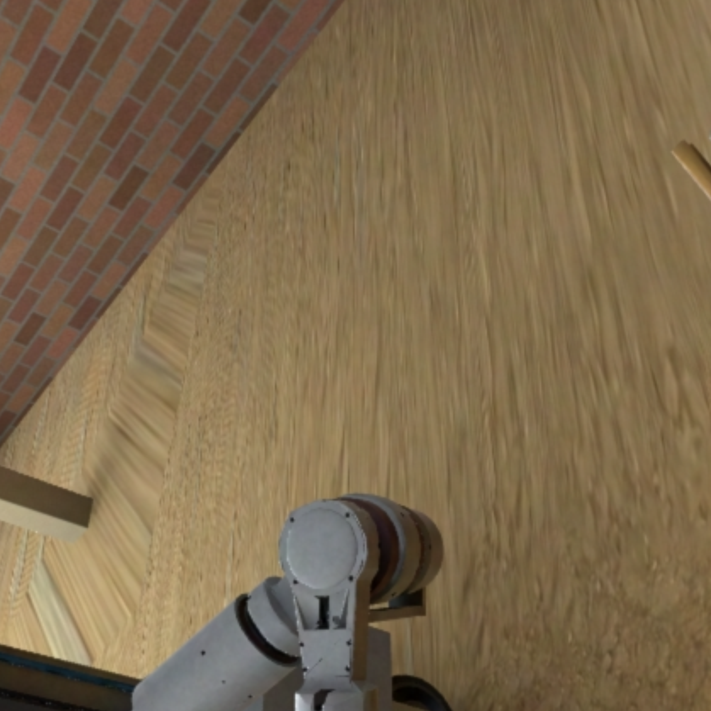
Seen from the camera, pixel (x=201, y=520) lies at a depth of 2.45 m.
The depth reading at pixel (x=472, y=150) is 2.07 m.
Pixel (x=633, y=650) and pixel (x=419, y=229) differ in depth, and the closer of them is pixel (x=633, y=650).
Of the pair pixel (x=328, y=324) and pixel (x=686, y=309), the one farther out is pixel (x=328, y=324).
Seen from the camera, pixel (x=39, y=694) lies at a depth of 1.18 m.
